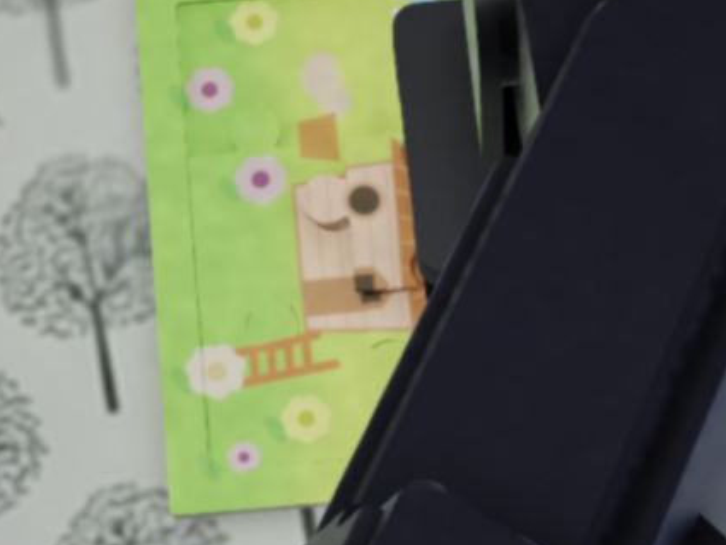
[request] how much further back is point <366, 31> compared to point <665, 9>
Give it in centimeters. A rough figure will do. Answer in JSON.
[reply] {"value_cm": 26}
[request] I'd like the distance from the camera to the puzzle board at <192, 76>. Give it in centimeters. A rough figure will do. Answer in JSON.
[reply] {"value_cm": 97}
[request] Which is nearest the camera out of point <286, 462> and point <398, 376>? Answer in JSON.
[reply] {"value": "point <398, 376>"}
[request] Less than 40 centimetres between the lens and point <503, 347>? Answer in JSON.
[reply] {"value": false}
